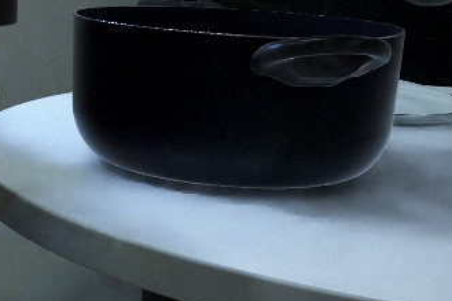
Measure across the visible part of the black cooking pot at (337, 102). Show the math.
True size ≈ 22.6 cm
Edges: (73, 75), (394, 116)
Size in pixels = √((394 − 73)² + (116 − 75)²) = 324 px
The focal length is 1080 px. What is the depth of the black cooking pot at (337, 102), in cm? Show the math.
Distance = focal length × true size ÷ size in pixels = 1080 × 22.6 ÷ 324 = 75.3 cm
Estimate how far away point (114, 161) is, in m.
0.76
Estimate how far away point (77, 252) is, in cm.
63.7
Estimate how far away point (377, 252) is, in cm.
60.3
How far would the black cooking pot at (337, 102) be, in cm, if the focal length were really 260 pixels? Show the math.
Distance = focal length × true size ÷ size in pixels = 260 × 22.6 ÷ 324 = 18.1 cm
